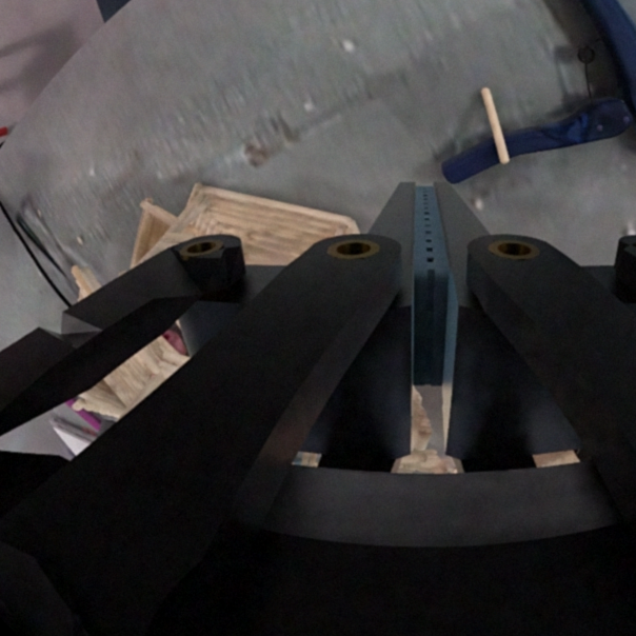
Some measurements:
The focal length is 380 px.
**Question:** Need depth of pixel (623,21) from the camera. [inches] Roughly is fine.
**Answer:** Around 4 in.

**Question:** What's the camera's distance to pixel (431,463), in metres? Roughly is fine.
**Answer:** Around 0.19 m.

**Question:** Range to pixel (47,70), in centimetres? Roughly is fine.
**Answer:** Around 86 cm.

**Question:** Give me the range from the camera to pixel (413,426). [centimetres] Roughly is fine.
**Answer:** Around 18 cm.

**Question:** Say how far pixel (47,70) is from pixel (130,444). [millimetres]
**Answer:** Around 1492 mm.

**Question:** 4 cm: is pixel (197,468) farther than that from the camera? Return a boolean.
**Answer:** False

